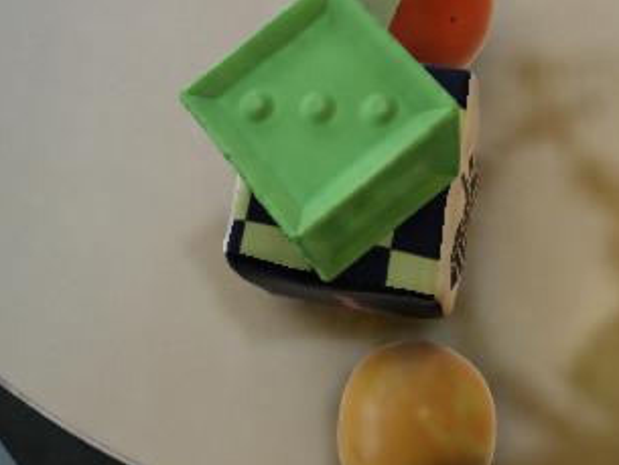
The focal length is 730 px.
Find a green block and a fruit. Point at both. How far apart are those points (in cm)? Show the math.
Green block: at (386, 153), depth ≈ 18.3 cm
Fruit: at (406, 407), depth ≈ 24.0 cm
Offset in the image plane ≈ 7.8 cm
Depth offset = 24.0 − 18.3 = 5.7 cm
Straight-line distance = √(offset in the image plane² + depth offset²) = √(7.8² + 5.7²) = 9.7 cm
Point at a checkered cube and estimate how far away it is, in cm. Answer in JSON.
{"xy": [404, 260], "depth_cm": 22.9}
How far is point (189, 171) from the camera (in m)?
0.334
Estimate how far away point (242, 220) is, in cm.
24.0
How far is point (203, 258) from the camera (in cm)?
32.3
